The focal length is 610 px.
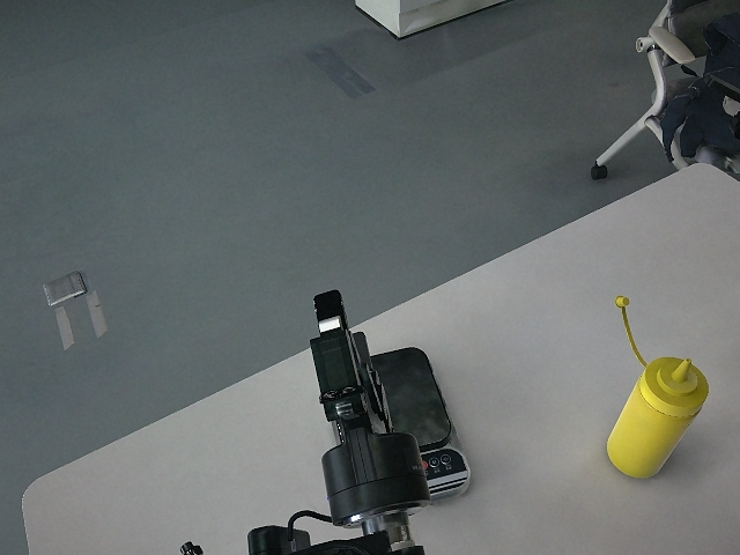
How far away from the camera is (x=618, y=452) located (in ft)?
2.334

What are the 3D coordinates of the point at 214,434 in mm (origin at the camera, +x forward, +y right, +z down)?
(795, -204, 205)

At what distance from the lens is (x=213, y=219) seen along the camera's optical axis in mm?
2195

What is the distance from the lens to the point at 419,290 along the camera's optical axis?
75.14 inches

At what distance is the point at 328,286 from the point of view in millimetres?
1945

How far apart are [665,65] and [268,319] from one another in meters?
1.401

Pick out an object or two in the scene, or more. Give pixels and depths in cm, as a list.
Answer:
- yellow seasoning bottle [645,427]: 64.3 cm

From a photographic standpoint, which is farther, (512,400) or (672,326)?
(672,326)

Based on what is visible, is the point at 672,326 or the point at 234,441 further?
the point at 672,326

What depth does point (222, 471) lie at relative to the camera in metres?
0.760

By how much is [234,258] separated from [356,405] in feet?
5.613

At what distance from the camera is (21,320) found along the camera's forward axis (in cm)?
193.1

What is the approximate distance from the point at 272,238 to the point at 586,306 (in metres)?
1.392

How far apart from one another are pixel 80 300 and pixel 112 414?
481mm

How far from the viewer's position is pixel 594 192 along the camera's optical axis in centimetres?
216.0

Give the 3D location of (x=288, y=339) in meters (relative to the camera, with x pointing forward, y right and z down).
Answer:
(1.815, -0.244, 0.185)

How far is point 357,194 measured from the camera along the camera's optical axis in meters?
2.233
